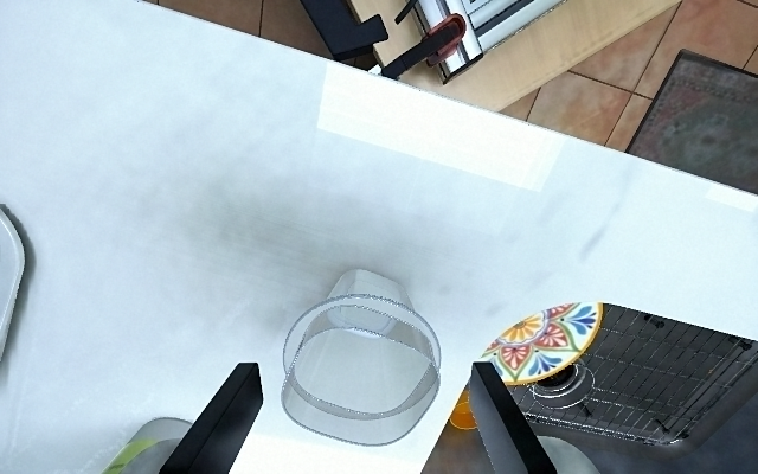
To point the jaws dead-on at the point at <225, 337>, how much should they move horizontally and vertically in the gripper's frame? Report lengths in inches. Left by 4.1 inches / down by 1.3 inches.
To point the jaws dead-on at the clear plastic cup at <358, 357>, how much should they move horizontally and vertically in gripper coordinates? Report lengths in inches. Left by 0.3 inches / down by 1.3 inches.
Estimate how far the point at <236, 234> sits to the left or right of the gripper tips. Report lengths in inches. Left by 3.2 inches.
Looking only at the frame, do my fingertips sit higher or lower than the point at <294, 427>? Higher.
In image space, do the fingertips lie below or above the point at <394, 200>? Below.
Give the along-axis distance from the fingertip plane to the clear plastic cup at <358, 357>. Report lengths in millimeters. 36 millimeters.
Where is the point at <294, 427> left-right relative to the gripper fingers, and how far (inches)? Left by 2.6 inches.
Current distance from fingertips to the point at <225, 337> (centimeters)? 12.3 centimeters.
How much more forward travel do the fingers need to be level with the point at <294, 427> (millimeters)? 61 millimeters.
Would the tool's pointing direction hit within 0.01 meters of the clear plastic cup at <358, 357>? No.
